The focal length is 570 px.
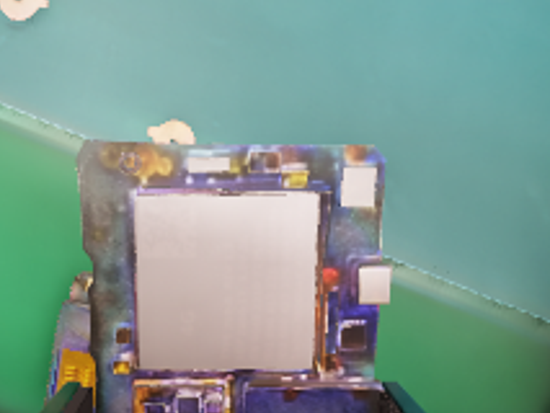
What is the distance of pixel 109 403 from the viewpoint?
130mm

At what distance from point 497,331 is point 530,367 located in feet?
0.081

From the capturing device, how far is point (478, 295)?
279 millimetres

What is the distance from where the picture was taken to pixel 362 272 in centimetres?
12.9

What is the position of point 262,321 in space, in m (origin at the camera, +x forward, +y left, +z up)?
(0.128, 0.004, -0.027)

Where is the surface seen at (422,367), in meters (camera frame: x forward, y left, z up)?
(0.277, -0.069, -0.079)

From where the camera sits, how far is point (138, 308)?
12.5 centimetres

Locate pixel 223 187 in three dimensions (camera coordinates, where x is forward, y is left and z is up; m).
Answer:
(0.128, 0.012, 0.004)

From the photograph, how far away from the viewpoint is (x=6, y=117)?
0.253 m

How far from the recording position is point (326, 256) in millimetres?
132

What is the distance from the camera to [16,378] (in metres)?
0.256

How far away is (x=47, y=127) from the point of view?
0.255 m

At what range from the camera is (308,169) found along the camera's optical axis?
0.425ft
